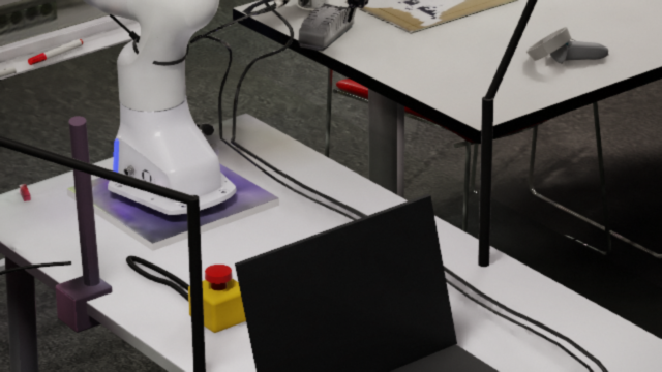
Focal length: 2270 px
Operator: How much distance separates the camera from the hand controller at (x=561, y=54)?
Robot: Approximately 4.30 meters.
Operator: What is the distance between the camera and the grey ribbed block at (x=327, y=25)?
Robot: Estimated at 4.38 meters.
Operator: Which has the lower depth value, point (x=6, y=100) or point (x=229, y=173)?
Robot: Point (x=229, y=173) is nearer the lens.
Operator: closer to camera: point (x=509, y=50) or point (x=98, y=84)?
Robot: Going with point (x=509, y=50).
